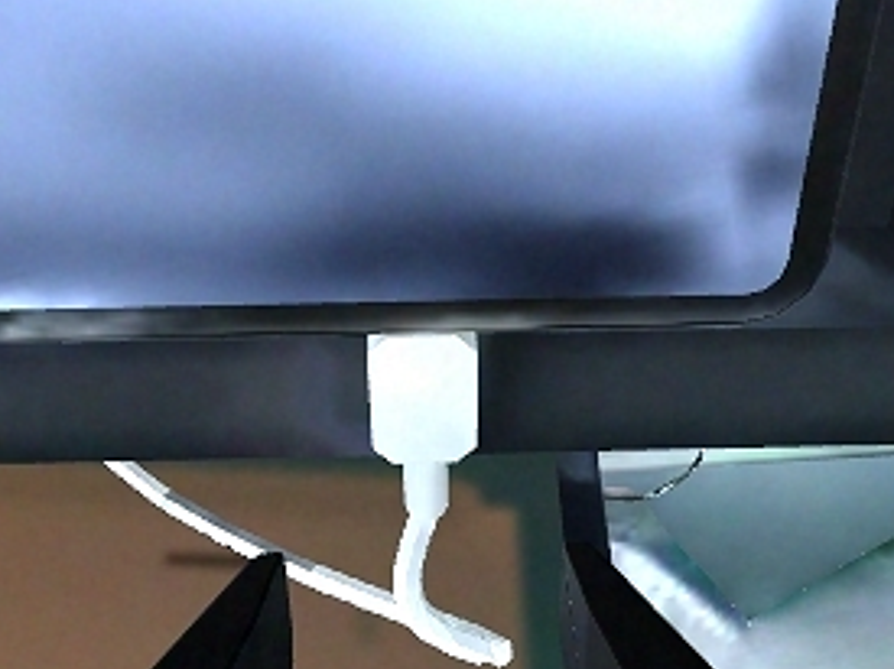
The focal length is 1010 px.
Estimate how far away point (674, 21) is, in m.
0.09
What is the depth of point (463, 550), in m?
0.41
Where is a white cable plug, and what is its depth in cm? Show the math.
Location: (440, 404)
Opposite edges: (370, 425), (477, 425)
Size in pixels = 477 - 370 = 107 px
Actual size ~ 1.3 cm
Depth = focal length * actual size / size in pixels = 1010 * 1.3 / 107 = 12.3 cm
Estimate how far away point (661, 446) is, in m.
0.13
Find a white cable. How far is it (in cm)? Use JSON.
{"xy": [404, 592], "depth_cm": 13.3}
